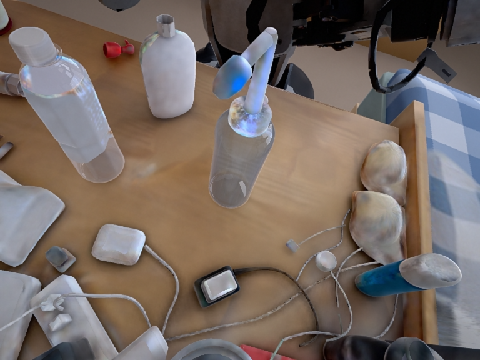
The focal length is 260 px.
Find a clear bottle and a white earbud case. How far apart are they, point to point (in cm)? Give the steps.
Clear bottle: pixel (236, 175), depth ≈ 31.2 cm
White earbud case: pixel (115, 243), depth ≈ 32.8 cm
Gap in the image plane ≈ 17.1 cm
Depth gap = 32.8 - 31.2 = 1.6 cm
Distance = √(gap in the image plane² + depth gap²) = √(17.1² + 1.6²) = 17.2 cm
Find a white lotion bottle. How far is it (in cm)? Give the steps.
Position in the image: (159, 71)
Opposite edges: (167, 14), (167, 118)
Span in the image = 118 - 14 = 104 px
Physical span ≈ 15.5 cm
Distance = focal length · physical span / span in the image = 260 · 15.5 / 104 = 38.8 cm
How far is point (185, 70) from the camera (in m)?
0.388
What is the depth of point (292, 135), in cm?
48.3
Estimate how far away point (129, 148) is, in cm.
41.8
